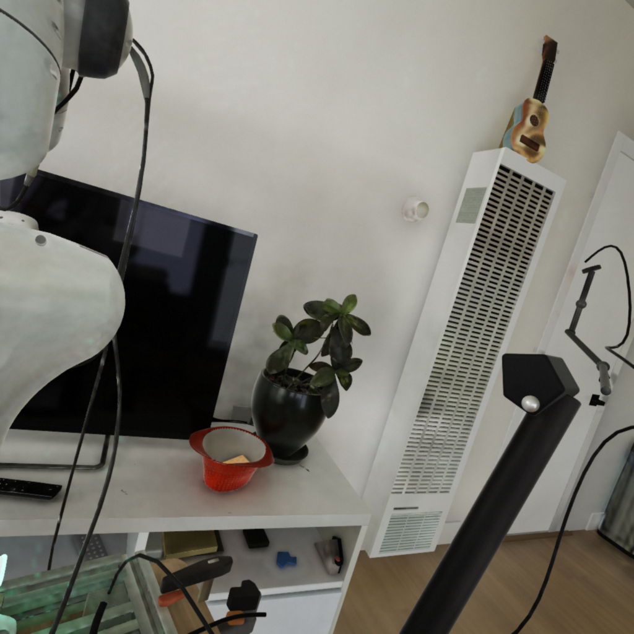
the black remote control at x=54, y=490 or the red bowl at x=224, y=446 nearer to camera
the black remote control

How much further from the camera does point x=319, y=159 appear to be than the potted plant at x=278, y=416? Report lengths in cm.
19.3 cm

Is distance camera to point x=106, y=171 smaller than 70 cm? (yes/no)
no

